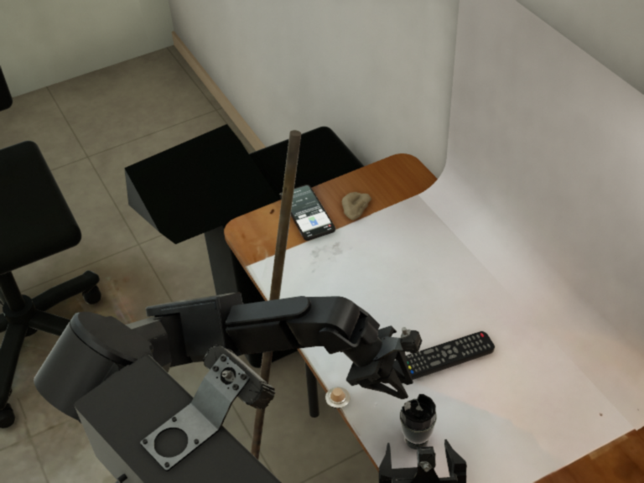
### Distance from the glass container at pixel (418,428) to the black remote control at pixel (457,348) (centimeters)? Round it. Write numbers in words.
twenty-four centimetres

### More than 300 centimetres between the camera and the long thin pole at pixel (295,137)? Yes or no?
no

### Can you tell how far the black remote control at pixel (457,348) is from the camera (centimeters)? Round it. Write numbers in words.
one hundred sixty-eight centimetres

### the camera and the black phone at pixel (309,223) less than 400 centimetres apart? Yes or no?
yes

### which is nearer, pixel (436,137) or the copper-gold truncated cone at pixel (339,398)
the copper-gold truncated cone at pixel (339,398)

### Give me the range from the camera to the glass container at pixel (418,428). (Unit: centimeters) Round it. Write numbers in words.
one hundred forty-nine centimetres

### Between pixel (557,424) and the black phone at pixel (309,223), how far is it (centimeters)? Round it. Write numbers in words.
sixty-eight centimetres

